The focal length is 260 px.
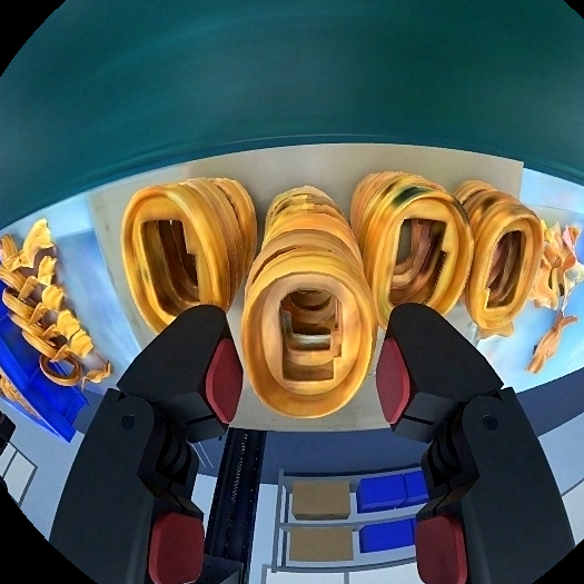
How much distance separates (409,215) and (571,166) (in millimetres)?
245

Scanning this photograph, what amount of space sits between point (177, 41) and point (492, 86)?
0.262 m

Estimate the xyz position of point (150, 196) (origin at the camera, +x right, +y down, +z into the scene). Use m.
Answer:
(-0.065, -0.042, 0.100)

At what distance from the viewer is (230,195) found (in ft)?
0.491

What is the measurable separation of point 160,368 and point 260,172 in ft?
0.493

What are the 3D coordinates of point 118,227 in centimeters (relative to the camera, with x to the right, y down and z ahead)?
(-17.2, -6.0, 20.8)

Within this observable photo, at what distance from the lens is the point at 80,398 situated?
0.407 meters

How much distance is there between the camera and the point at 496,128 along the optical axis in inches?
5.26

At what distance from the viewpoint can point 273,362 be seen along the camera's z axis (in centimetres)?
12.6

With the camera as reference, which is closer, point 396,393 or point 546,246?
point 396,393

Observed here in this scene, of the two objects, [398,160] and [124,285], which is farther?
[124,285]

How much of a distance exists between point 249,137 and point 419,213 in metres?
0.133

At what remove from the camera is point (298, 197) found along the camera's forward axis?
0.509 feet

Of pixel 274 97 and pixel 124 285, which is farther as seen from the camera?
pixel 124 285

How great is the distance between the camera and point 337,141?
0.163 meters

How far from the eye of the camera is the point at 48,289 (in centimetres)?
23.4

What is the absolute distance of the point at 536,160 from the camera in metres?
0.137
